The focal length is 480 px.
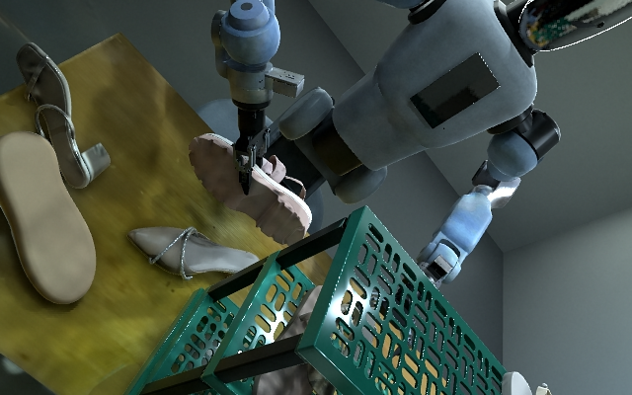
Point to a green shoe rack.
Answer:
[221,373]

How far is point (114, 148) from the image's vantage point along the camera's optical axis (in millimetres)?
957

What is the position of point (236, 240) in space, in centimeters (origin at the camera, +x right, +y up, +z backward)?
(-18.2, -9.8, -109.4)

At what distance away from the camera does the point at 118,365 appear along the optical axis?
0.792 metres

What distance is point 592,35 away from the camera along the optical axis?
31.20 inches

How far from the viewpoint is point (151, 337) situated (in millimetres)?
854

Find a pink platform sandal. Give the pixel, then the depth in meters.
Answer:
(268, 212), 0.937 meters

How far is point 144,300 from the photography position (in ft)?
2.863

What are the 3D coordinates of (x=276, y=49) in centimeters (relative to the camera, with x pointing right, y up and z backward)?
(-6.5, 23.9, -77.5)

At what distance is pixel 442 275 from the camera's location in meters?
1.071

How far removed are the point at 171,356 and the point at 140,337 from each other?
0.085 metres

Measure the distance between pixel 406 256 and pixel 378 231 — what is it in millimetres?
66

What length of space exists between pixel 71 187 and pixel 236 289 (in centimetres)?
34.9

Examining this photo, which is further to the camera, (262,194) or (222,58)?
(262,194)

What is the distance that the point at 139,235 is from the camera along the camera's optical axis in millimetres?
893

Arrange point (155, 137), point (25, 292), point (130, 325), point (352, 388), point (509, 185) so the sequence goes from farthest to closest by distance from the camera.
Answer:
point (509, 185), point (155, 137), point (130, 325), point (25, 292), point (352, 388)

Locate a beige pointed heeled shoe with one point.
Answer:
(182, 251)

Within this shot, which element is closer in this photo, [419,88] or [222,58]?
[222,58]

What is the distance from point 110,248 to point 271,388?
410 millimetres

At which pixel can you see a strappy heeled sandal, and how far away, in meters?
(53, 107), 0.816 meters

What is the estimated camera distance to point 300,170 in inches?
53.22
